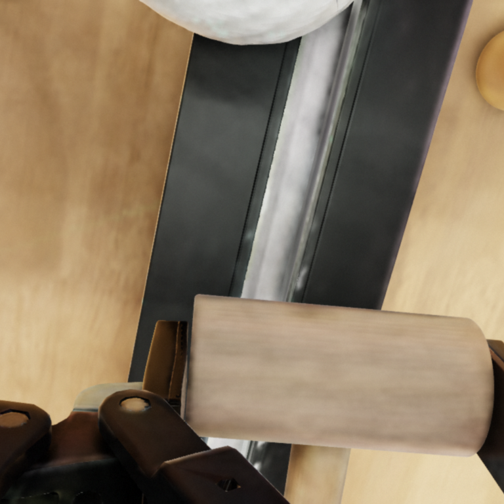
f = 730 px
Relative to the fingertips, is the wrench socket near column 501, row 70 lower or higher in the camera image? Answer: In the camera image, the wrench socket near column 501, row 70 appears higher than the fingertips.
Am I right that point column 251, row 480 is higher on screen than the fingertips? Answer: No.
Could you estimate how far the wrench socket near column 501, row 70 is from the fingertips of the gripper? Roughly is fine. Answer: About 11 cm straight-line.
